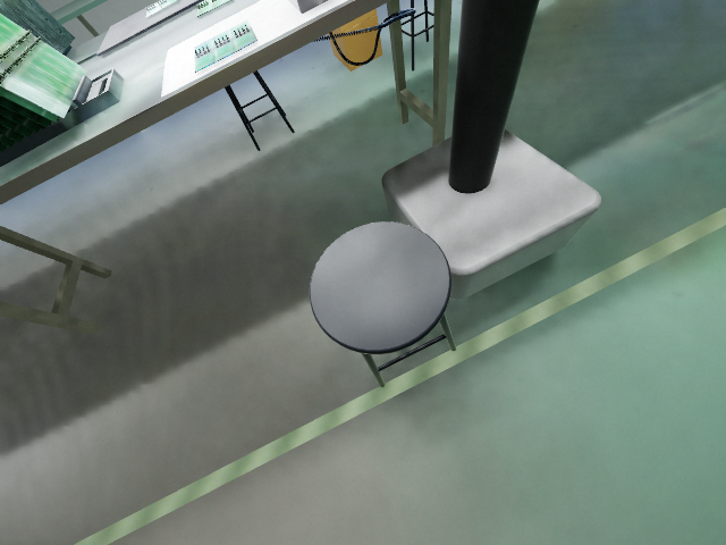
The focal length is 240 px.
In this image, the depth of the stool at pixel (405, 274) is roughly 492mm.
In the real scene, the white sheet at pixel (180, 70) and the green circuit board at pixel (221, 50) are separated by 102mm, point to point.
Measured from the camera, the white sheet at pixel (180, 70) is 509mm away.
